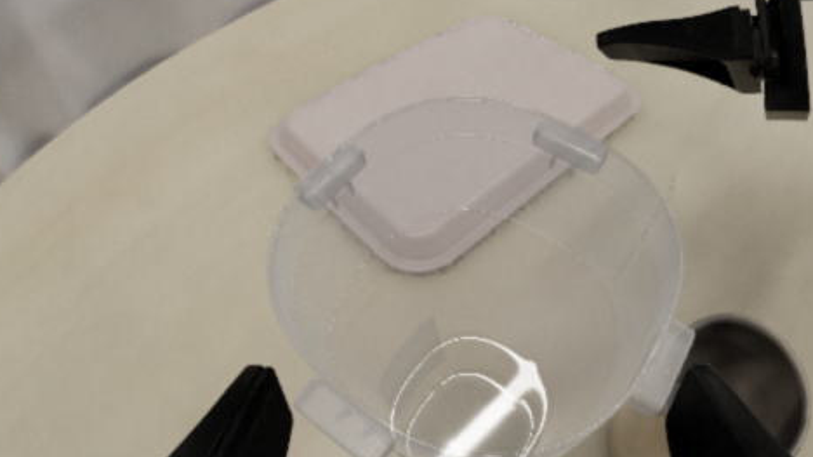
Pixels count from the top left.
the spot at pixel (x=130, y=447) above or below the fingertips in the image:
below
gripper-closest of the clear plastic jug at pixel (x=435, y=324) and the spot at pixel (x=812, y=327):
the clear plastic jug
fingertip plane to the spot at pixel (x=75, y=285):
5.4 in
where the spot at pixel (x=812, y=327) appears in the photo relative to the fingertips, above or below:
above
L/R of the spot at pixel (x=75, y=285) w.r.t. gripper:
left
